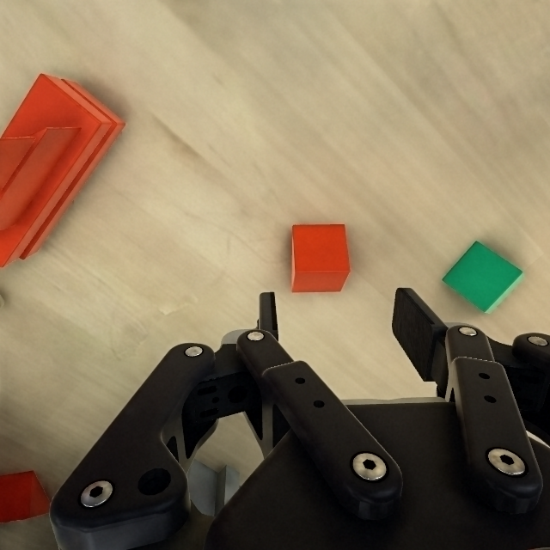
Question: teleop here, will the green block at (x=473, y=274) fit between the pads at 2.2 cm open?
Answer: nope

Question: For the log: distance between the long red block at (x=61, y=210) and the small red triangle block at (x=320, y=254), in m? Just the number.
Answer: 0.136

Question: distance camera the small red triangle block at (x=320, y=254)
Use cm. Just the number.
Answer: 20.8

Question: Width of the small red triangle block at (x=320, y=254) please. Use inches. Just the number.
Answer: 1.2

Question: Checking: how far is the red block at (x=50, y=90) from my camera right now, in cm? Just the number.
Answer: 16.2

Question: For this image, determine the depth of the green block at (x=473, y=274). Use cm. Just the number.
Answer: 22.2

